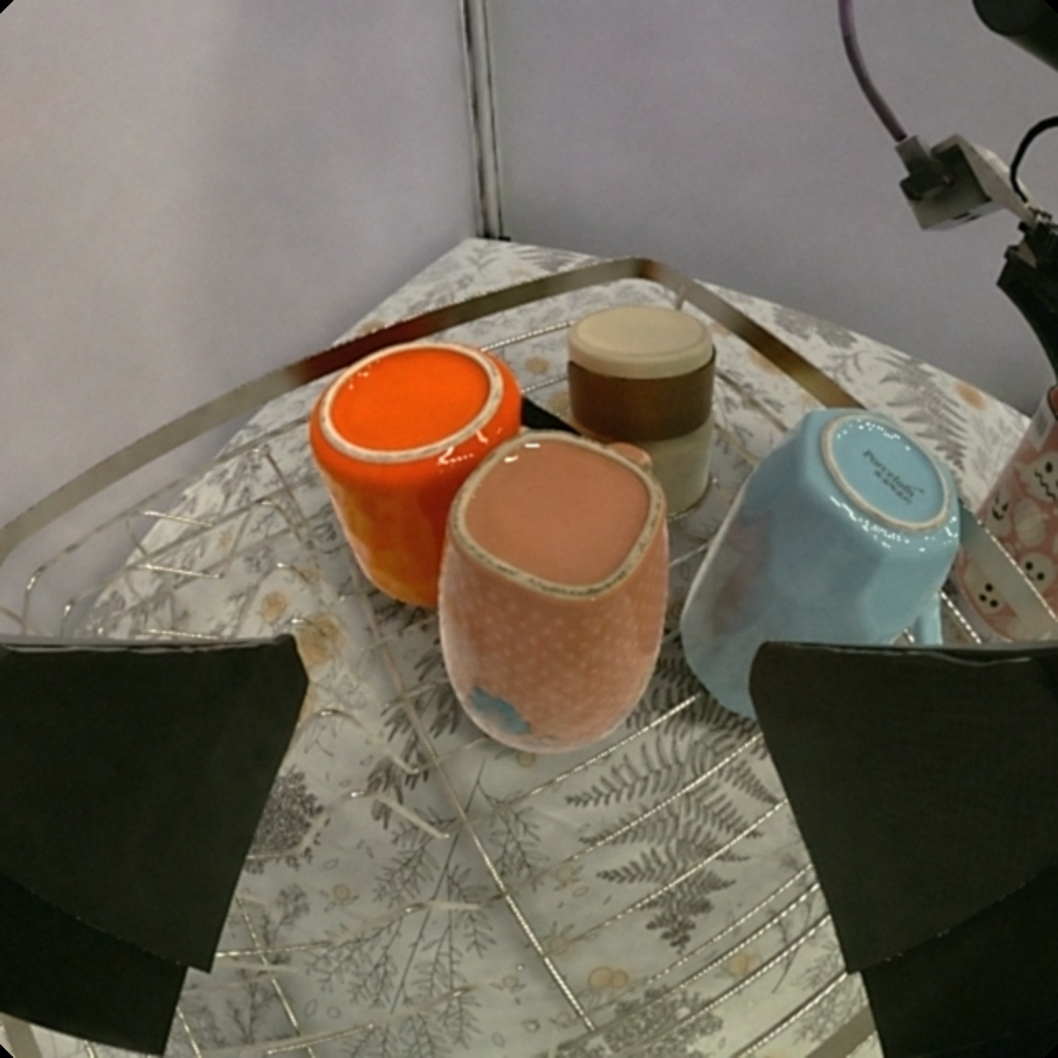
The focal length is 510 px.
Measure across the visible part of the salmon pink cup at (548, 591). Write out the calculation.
Physical span ≈ 6.3 cm
Edge pixels: (438, 591), (667, 591)
Apparent span = 667 - 438 = 229 px
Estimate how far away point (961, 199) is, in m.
0.119
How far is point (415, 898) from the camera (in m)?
0.175
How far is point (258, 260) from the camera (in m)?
0.311
